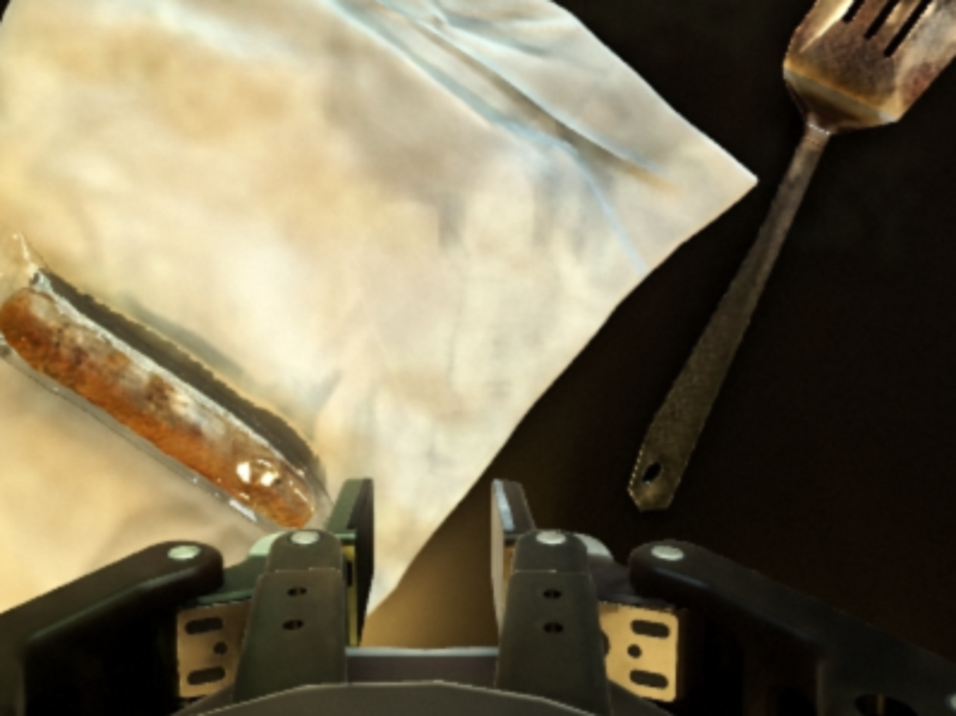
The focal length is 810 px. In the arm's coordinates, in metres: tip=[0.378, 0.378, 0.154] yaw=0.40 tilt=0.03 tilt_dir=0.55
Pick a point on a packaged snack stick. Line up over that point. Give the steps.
Packaged snack stick: at (70, 362)
Spot straight below the gripper: (424, 400)
Error right in the picture ≈ -0.128 m
Error up in the picture ≈ 0.019 m
Picture right, in the arm's axes = (cos(yaw), sin(yaw)) = (cos(0.40), sin(0.40)) = (0.921, 0.389)
Picture up, in the arm's axes = (-sin(yaw), cos(yaw)) = (-0.389, 0.921)
Move = error right × picture right + error up × picture up = -0.128 × (0.921, 0.389) + 0.019 × (-0.389, 0.921) = (-0.125, -0.032) m
New position = tip + move = (0.378, 0.378) + (-0.125, -0.032) = (0.253, 0.346) m
Length of the move = √((-0.125)² + (-0.032)²) = 0.129 m
Lined up before the move (within 0.02 m)? 0.129 ≥ 0.02, so no
